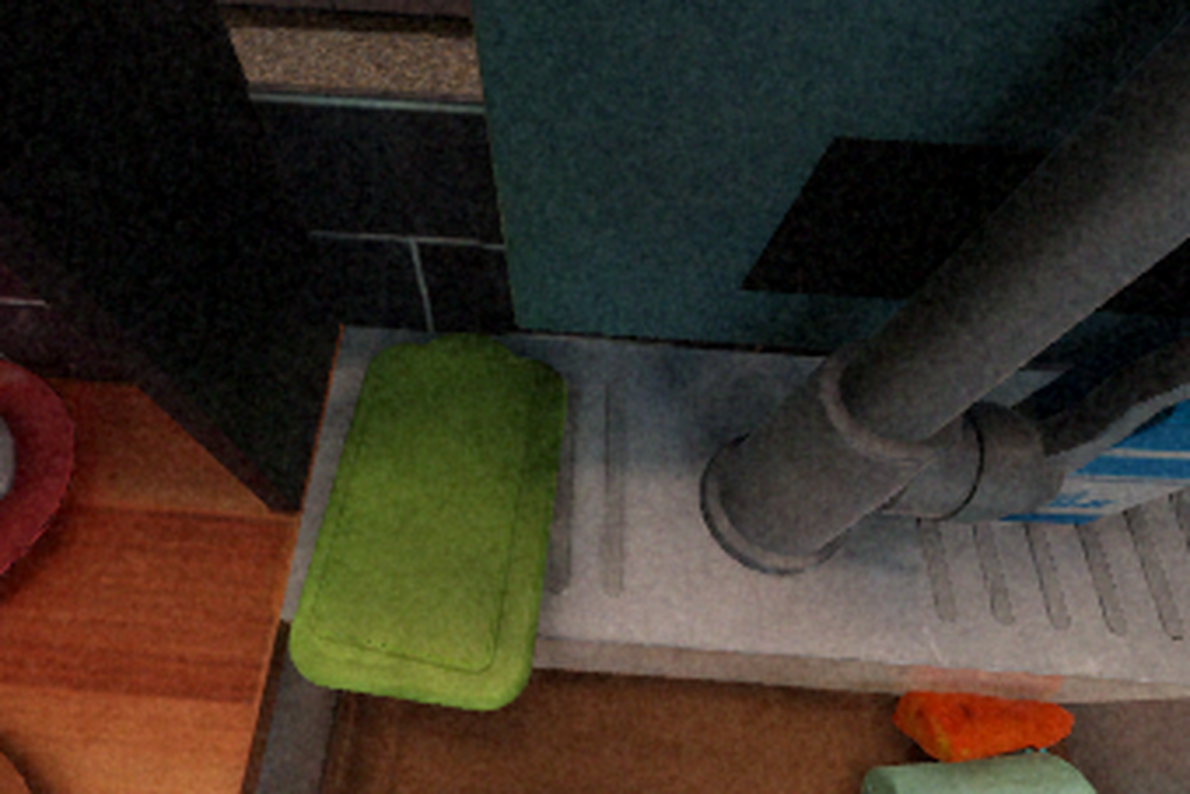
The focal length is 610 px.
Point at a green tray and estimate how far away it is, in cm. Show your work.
Position in the image: (453, 491)
Endpoints: (403, 698), (461, 332)
Size in pixels = sqrt((461 - 403)**2 + (698 - 332)**2) = 371 px
True size ~ 12.7 cm
Distance from the camera = focal length * true size / size in pixels = 610 * 12.7 / 371 = 20.9 cm
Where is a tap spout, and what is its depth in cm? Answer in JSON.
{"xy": [1030, 274], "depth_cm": 9.6}
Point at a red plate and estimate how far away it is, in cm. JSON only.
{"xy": [47, 463], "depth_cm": 20.3}
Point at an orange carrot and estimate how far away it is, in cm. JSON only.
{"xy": [971, 736], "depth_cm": 23.1}
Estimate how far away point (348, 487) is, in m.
0.202
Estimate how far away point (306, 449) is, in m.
0.210
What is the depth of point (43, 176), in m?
0.094
